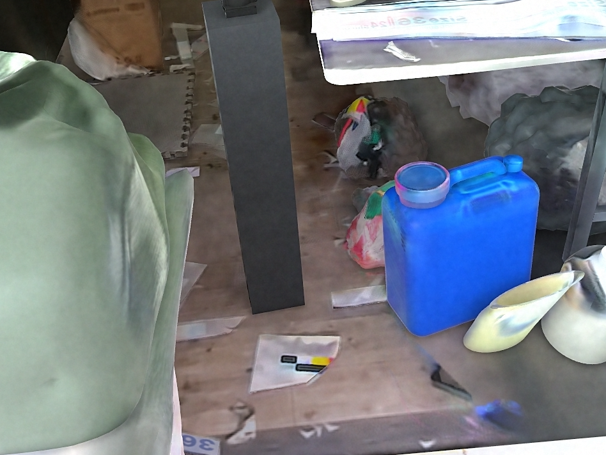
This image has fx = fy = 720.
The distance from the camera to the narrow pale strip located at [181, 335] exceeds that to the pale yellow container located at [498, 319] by twenty-four centimetres.
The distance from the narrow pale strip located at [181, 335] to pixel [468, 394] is seventy-two centimetres.
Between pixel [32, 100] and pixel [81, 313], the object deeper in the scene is pixel [32, 100].
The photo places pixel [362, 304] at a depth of one hundred eighty-seven centimetres.
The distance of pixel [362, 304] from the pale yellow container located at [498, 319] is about thirty-nine centimetres.
